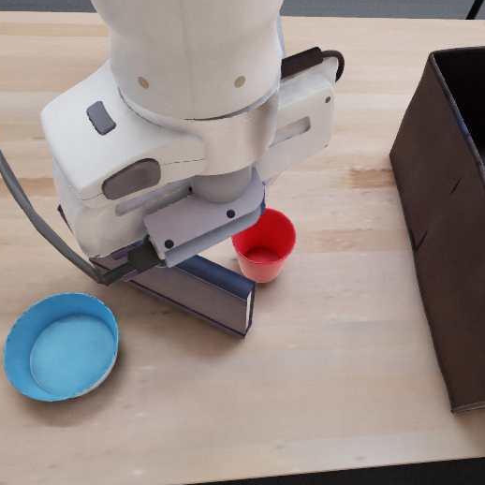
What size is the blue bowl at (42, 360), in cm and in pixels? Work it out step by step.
Actual span ≈ 11.5 cm
Edges: (48, 297), (73, 396)
Apparent span = √((73 - 48)² + (396 - 297)²) = 102 px
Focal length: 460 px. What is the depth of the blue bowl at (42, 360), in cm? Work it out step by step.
Depth = focal length × actual span / apparent span = 460 × 11.5 / 102 = 51.9 cm
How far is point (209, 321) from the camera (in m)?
0.566
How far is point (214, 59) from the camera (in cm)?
19.7
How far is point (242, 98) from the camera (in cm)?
22.1
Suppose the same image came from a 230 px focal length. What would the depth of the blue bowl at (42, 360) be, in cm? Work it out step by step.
Depth = focal length × actual span / apparent span = 230 × 11.5 / 102 = 25.9 cm
